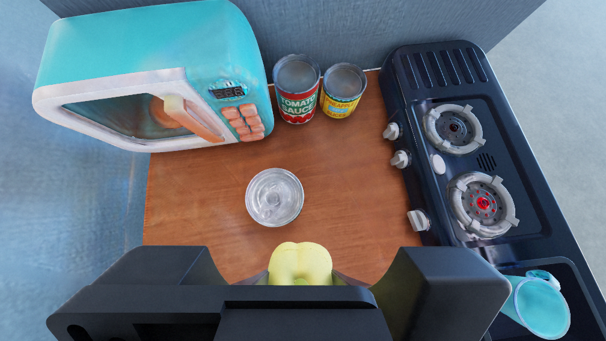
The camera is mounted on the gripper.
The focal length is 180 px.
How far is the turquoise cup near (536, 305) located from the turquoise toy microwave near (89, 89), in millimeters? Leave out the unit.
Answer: 552
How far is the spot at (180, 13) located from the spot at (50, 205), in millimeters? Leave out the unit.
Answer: 312
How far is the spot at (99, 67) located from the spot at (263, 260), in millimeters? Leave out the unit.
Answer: 281
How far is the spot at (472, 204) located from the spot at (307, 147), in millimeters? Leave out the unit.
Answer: 246
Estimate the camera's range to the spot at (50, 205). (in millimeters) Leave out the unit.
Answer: 247
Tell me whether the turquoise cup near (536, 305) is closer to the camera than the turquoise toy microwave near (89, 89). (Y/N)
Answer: N
